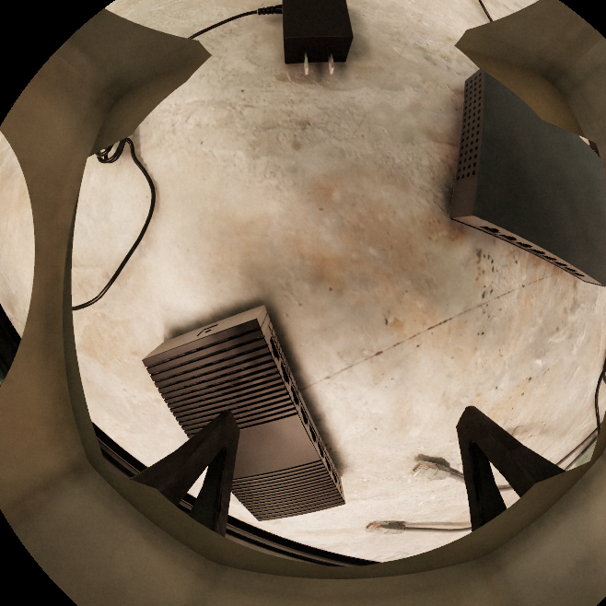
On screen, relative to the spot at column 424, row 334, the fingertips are lower.
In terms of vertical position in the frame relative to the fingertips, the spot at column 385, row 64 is further up.
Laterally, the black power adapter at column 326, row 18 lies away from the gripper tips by 1 cm to the left.
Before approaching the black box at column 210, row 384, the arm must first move 7 cm to the left and 0 cm up.
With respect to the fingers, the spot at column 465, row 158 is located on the right.
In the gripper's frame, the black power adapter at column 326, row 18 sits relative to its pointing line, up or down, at 18 cm up.
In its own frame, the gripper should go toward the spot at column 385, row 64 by 2 cm to the right and 17 cm up.
